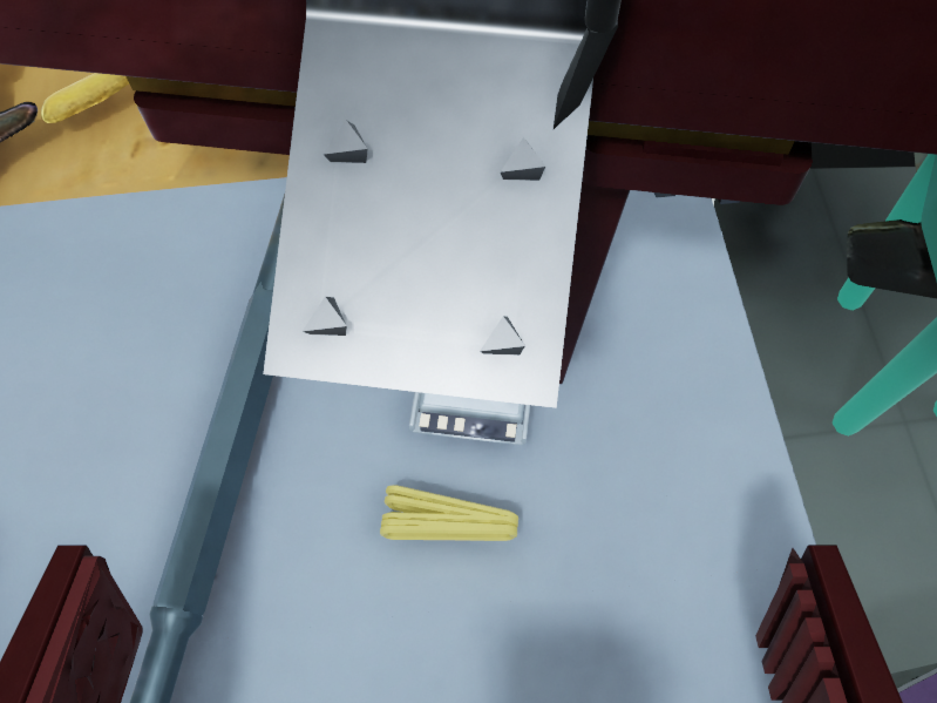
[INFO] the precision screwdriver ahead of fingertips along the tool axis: 0.031 meters
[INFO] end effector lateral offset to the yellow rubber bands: 0.002 meters right
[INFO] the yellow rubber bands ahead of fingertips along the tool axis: 0.028 meters
